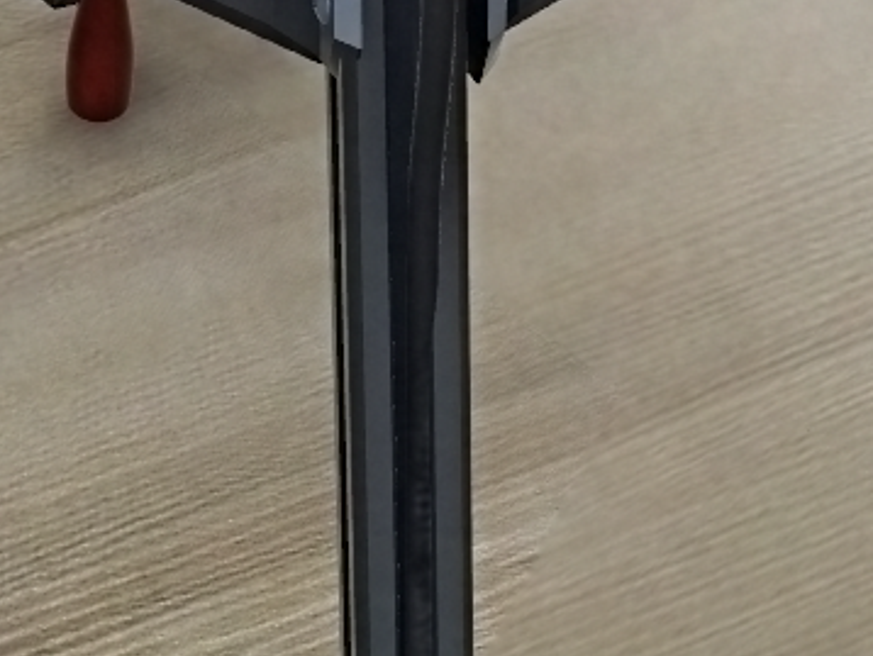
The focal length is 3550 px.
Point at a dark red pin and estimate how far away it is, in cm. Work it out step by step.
Pixel: (106, 49)
Opposite edges: (68, 40), (134, 40)
Size in the image = 134 - 68 = 66 px
Real size ~ 1.8 cm
Depth = focal length * real size / size in the image = 3550 * 1.8 / 66 = 96.8 cm
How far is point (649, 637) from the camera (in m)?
0.892
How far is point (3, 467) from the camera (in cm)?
91.7
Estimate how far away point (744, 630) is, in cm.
89.5
